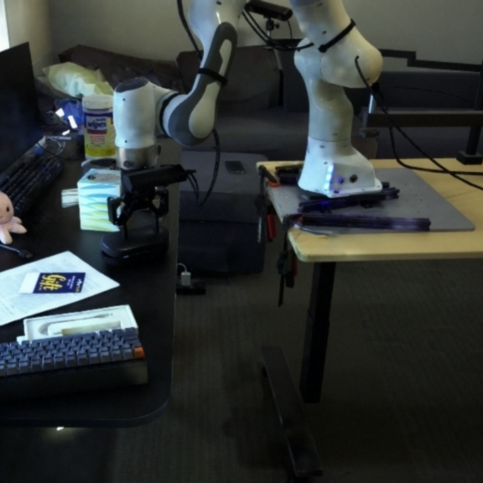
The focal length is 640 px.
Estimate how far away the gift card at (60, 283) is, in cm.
139.5
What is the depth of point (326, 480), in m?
1.839
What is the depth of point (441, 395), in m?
2.181
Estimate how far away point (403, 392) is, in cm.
219.8
